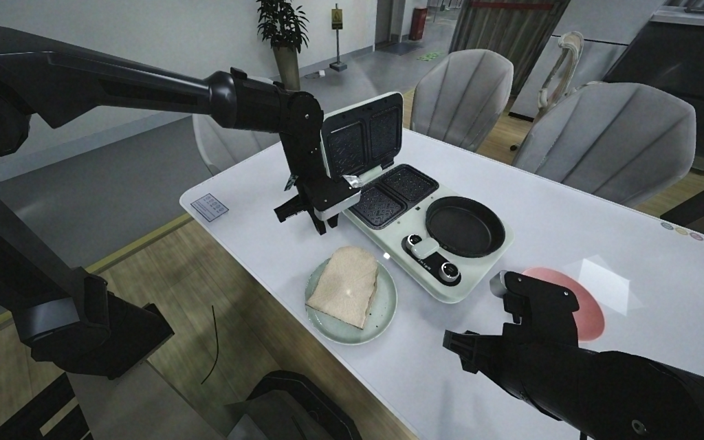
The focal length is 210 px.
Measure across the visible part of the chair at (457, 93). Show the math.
Physical span ≈ 46.1 cm
Edge pixels: (420, 80), (503, 109)
Span in the image = sqrt((503 - 420)^2 + (109 - 80)^2) = 88 px
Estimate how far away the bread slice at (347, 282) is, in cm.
38.6
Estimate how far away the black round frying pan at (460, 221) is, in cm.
45.9
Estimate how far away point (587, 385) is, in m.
0.133
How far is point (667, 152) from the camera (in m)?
0.746
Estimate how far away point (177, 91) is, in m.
0.199
